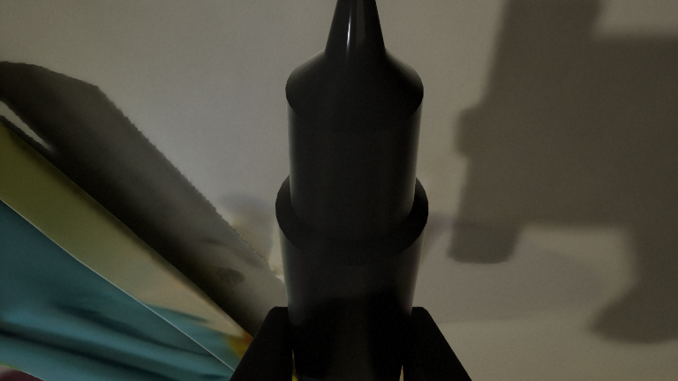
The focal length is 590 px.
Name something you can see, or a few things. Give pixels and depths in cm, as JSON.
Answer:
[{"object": "black marker pen", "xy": [351, 100], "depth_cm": 5.6}]

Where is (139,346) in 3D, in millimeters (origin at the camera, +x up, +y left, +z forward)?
(-57, 73, 217)

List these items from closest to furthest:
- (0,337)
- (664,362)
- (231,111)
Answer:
(231,111)
(0,337)
(664,362)

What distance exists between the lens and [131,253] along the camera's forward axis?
0.168 metres

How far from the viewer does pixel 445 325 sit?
25.3cm

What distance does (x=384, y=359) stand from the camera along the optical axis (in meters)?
0.089

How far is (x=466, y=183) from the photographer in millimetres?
185

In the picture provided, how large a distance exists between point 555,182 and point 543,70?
0.046 m

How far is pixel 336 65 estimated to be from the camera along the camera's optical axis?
56 mm

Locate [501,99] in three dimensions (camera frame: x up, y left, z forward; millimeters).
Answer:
(25, -44, 160)

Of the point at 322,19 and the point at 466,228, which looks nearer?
the point at 322,19

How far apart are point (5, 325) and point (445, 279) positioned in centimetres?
15.8

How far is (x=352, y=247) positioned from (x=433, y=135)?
0.107 metres

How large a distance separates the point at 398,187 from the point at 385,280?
0.54 inches

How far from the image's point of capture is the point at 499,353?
0.274 meters

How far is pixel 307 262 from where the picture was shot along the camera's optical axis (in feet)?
0.229

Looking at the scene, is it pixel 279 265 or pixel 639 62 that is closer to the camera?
pixel 639 62

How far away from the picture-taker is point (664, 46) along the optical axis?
148mm
